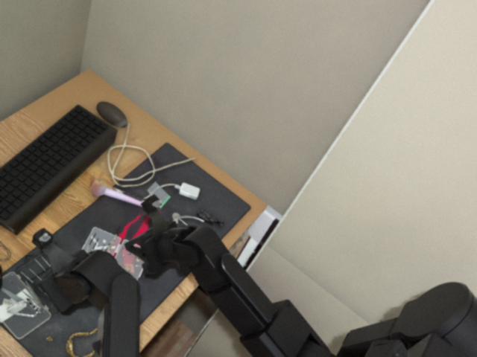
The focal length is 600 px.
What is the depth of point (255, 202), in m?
1.493
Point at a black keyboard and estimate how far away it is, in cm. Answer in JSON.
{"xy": [59, 160], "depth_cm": 135.9}
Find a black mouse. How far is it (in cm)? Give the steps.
Position in the image: (103, 108)
Endpoints: (97, 104), (127, 124)
Span in the image = sqrt((127 - 97)^2 + (124 - 104)^2) = 36 px
Physical span: about 9.2 cm
Distance = focal length * physical span / span in the image = 600 * 9.2 / 36 = 153.3 cm
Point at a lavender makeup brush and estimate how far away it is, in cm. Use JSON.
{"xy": [104, 189], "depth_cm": 133.7}
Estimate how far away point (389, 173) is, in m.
0.956
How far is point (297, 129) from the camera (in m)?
1.312
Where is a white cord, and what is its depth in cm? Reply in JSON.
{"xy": [136, 185], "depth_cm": 139.8}
